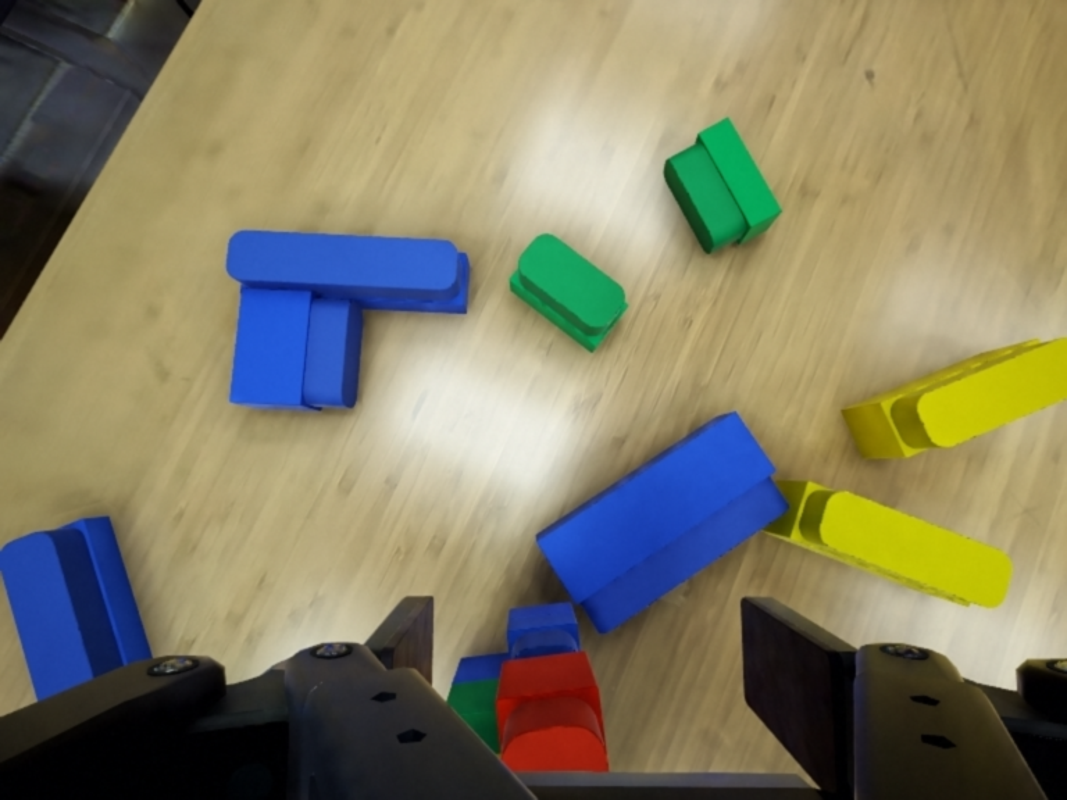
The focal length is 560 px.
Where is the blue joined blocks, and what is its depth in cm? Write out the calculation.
Pixel: (249, 261)
Endpoints: (226, 265), (469, 277)
Apparent size = √((469 - 226)² + (277 - 265)²) = 243 px
True size ≈ 12.9 cm
Depth = focal length · true size / apparent size = 560 · 12.9 / 243 = 29.7 cm
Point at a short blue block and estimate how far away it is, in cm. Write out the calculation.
Pixel: (277, 345)
Endpoints: (292, 409), (302, 290)
Apparent size = √((302 - 292)² + (409 - 290)²) = 119 px
True size ≈ 6.5 cm
Depth = focal length · true size / apparent size = 560 · 6.5 / 119 = 30.6 cm
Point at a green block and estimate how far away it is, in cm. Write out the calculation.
Pixel: (582, 300)
Endpoints: (521, 254), (614, 325)
Apparent size = √((614 - 521)² + (325 - 254)²) = 117 px
True size ≈ 6.5 cm
Depth = focal length · true size / apparent size = 560 · 6.5 / 117 = 31.1 cm
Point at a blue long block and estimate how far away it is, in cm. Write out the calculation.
Pixel: (696, 507)
Endpoints: (565, 587), (765, 454)
Apparent size = √((765 - 565)² + (587 - 454)²) = 240 px
True size ≈ 12.6 cm
Depth = focal length · true size / apparent size = 560 · 12.6 / 240 = 29.4 cm
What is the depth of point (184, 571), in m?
0.32
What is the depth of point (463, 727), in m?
0.05
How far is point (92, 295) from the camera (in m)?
0.33
